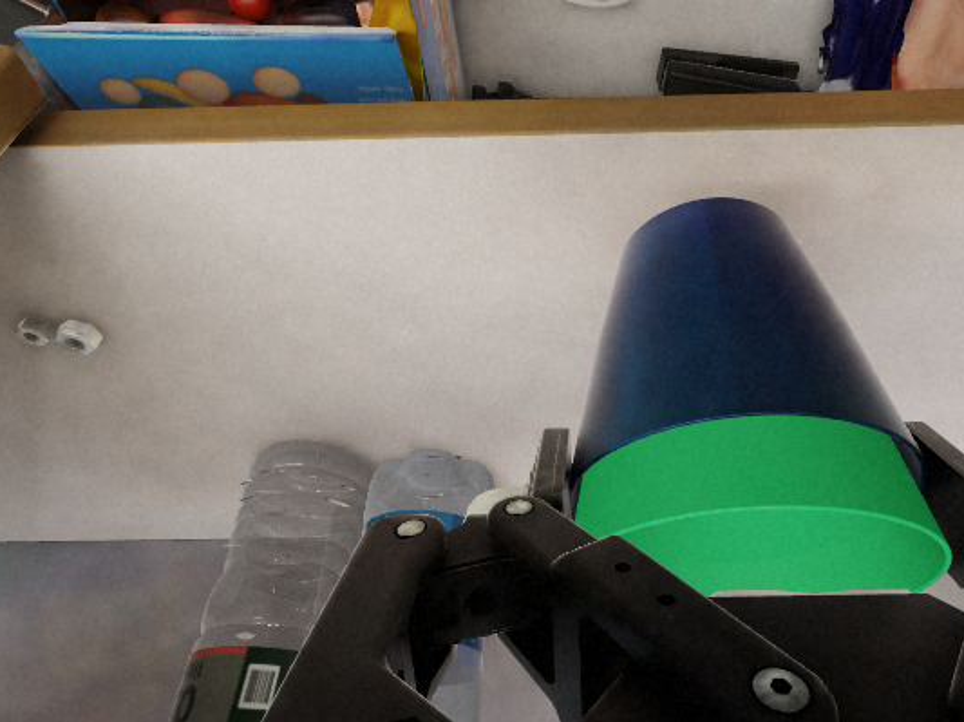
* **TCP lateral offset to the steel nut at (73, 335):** 24.4 cm left
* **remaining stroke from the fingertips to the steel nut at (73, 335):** 9.0 cm
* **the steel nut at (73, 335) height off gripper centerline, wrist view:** 0.2 cm up
